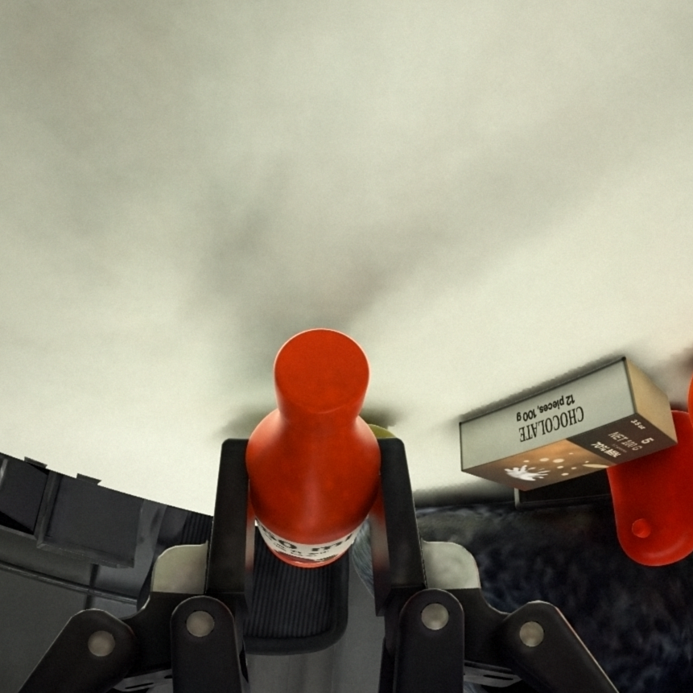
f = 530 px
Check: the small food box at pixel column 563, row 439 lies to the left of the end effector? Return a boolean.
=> false
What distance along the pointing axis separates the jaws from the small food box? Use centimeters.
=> 2.0 cm
